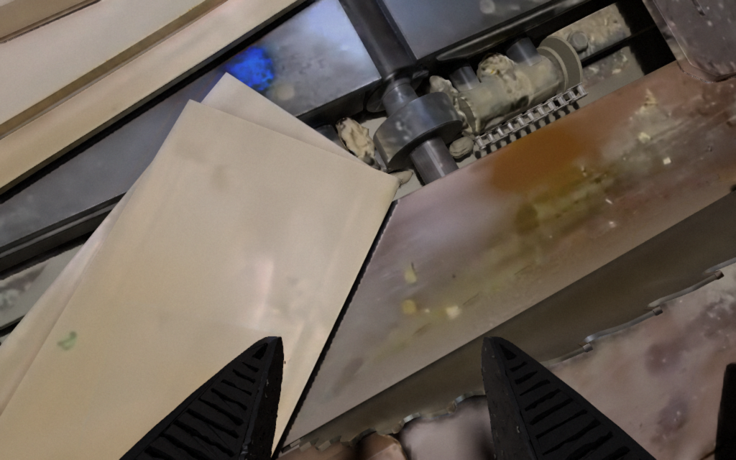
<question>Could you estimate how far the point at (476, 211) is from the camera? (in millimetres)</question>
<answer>about 493 mm</answer>
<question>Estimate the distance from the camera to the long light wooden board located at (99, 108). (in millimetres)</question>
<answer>about 469 mm</answer>
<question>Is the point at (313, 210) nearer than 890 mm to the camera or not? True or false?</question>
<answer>true</answer>
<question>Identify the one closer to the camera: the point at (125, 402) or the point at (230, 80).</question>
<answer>the point at (125, 402)</answer>
